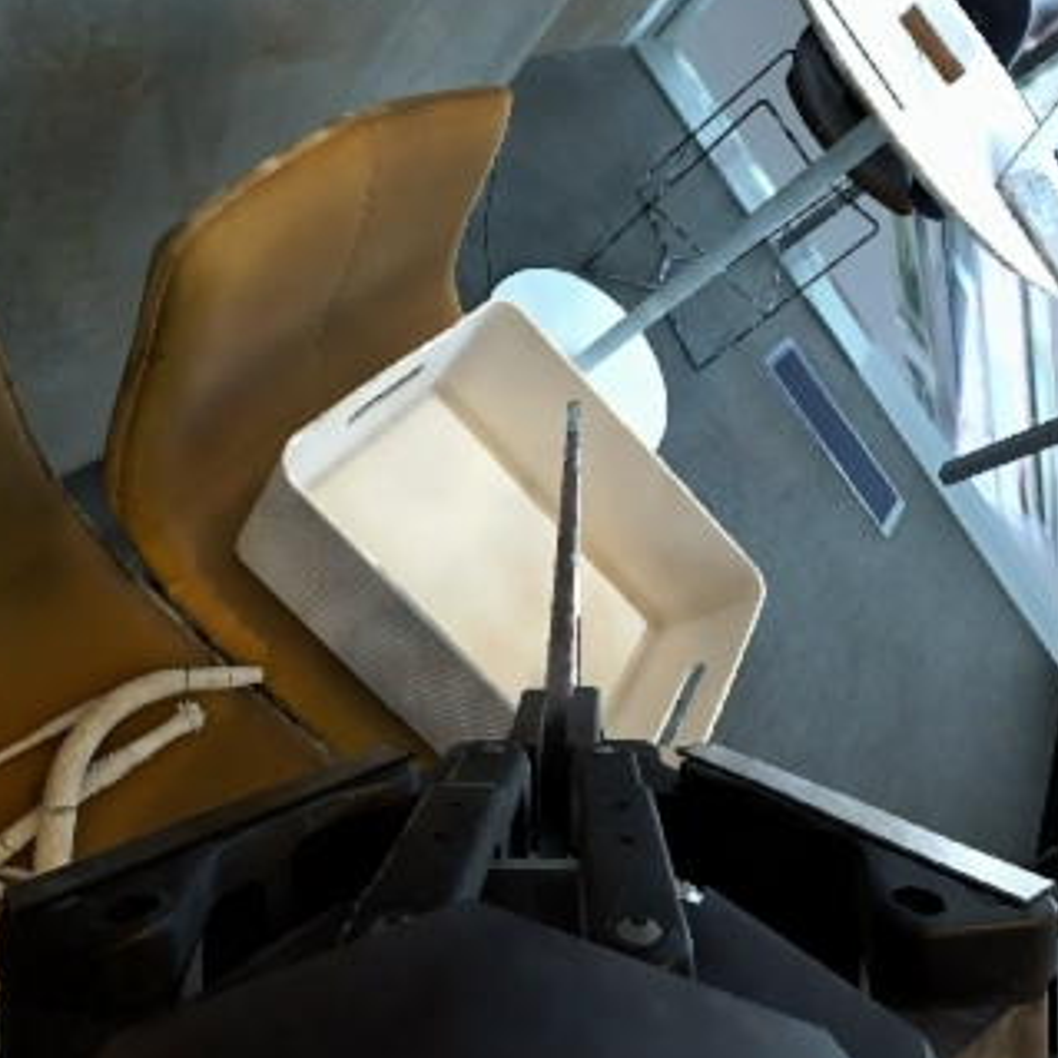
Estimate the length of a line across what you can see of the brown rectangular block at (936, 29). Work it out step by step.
Physical span ≈ 14.0 cm
Opposite edges: (914, 0), (968, 72)
Span in pixels = sqrt((968 - 914)^2 + (72 - 0)^2) = 90 px
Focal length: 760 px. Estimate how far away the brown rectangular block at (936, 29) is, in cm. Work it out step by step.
Distance from the camera = focal length * physical span / span in pixels = 760 * 14.0 / 90 = 118.2 cm
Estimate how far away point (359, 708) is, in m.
0.602
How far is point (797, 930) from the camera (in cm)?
11.1
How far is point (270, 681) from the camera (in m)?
0.571
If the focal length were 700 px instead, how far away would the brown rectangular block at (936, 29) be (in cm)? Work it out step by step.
Distance from the camera = focal length * physical span / span in pixels = 700 * 14.0 / 90 = 108.9 cm
